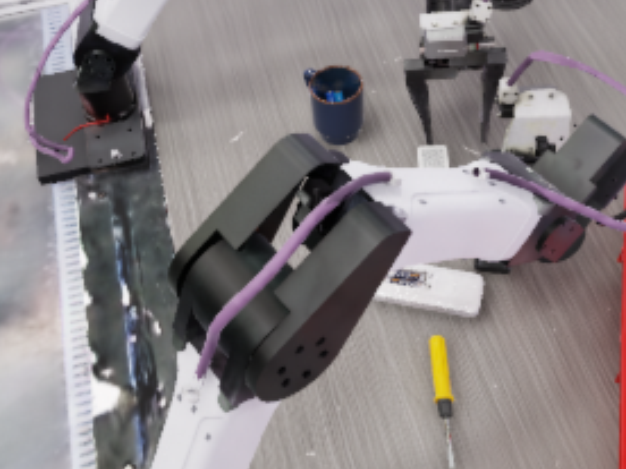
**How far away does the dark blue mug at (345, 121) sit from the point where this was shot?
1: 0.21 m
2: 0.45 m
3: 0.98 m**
3

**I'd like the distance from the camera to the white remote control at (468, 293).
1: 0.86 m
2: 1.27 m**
1

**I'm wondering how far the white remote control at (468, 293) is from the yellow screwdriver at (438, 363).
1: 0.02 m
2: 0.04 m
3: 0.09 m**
3

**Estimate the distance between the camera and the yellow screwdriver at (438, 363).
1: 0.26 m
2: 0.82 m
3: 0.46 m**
2

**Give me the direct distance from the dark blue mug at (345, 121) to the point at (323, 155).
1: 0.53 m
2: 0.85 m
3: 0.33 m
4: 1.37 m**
1

